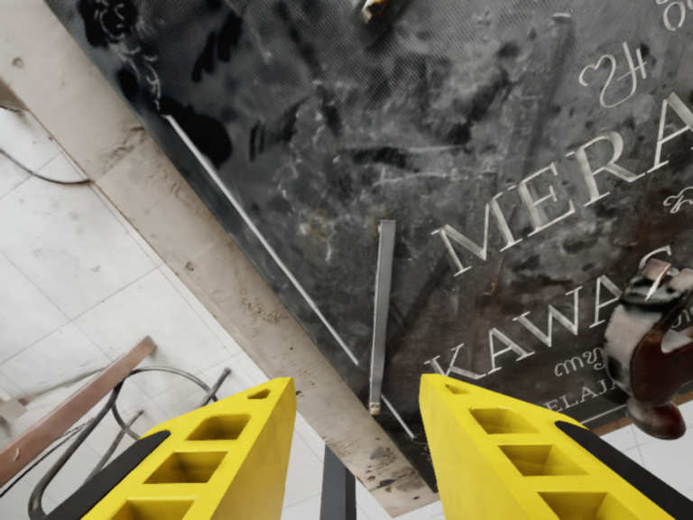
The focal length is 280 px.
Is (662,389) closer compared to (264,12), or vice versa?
(264,12)

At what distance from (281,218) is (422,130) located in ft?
0.29

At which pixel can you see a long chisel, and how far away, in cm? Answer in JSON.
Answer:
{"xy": [381, 321], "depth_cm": 17.4}

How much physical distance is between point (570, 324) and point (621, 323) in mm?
24

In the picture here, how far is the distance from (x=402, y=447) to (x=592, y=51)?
0.27 metres

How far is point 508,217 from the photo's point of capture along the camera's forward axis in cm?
15.6

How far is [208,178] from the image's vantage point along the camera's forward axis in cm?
14.9

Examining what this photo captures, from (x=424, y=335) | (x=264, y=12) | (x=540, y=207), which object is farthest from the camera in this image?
(x=424, y=335)

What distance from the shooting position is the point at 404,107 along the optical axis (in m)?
0.14

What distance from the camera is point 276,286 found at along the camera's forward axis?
0.556ft

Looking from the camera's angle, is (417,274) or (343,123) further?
(417,274)

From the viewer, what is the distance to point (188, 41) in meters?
0.13

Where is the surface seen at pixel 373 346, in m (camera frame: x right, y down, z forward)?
(0.017, 0.056, 0.180)

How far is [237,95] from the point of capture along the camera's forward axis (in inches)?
5.36

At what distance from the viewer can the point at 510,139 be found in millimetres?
143

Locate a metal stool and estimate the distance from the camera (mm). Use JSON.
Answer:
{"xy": [37, 508], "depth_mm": 595}

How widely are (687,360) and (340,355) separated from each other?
0.20m

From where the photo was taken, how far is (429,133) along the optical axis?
0.14m

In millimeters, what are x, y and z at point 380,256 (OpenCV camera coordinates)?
(20, -2, 160)
